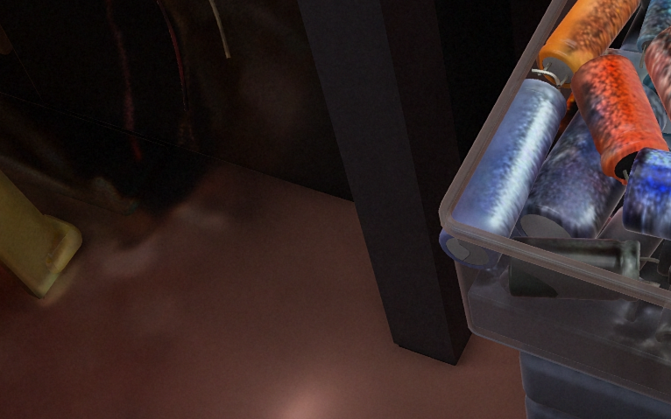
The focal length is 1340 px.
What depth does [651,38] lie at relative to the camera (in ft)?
0.894

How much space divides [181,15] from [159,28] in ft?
0.130

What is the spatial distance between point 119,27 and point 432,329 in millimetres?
369

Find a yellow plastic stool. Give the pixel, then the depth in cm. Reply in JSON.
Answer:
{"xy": [24, 253], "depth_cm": 115.7}

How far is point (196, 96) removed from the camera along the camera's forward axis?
3.822 feet

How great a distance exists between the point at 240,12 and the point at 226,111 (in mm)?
153

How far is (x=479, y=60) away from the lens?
0.932 meters

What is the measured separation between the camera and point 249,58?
1.073 meters

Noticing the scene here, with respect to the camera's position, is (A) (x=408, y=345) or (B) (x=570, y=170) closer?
(B) (x=570, y=170)

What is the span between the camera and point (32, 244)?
1.164 meters

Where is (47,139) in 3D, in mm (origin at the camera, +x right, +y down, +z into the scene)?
(-273, -67, 1278)

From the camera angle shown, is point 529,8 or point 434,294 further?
point 434,294

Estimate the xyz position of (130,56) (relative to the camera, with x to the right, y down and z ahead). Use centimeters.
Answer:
(-17.8, -13.3, 116.3)

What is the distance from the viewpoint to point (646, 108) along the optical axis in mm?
260

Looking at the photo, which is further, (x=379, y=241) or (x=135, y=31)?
(x=135, y=31)

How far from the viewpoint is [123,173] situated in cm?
123.9

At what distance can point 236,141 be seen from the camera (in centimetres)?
119.7

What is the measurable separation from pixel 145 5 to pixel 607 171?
0.864 metres

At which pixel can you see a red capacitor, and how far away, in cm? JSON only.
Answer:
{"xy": [635, 124], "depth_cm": 25.6}
